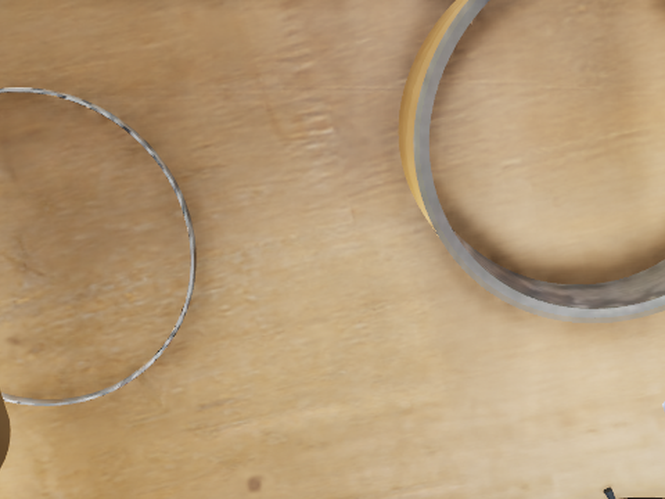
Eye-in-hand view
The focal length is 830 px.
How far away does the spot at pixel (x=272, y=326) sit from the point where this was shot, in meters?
~0.208 m.
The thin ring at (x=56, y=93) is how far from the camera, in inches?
~7.7 in.
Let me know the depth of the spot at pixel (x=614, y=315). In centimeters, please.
~18.0 cm.
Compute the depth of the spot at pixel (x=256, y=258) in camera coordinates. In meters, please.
~0.204 m.
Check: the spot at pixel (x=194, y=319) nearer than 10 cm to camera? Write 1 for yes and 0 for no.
0
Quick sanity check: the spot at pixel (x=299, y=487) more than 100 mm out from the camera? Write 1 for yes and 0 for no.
1
